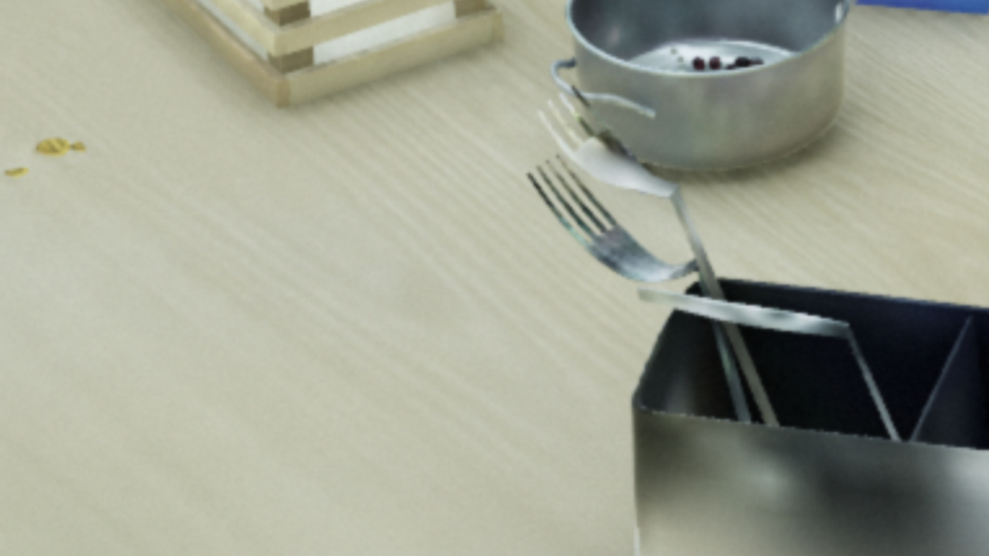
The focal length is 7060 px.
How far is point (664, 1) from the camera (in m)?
3.06
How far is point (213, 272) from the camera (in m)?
2.92
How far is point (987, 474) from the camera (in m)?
2.58
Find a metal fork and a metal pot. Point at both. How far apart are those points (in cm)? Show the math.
Metal fork: pixel (627, 252), depth ≈ 270.0 cm
Metal pot: pixel (643, 91), depth ≈ 295.8 cm
Gap in the image plane ≈ 5.1 cm
Depth gap = 295.8 - 270.0 = 25.8 cm
Distance = √(gap in the image plane² + depth gap²) = √(5.1² + 25.8²) = 26.3 cm
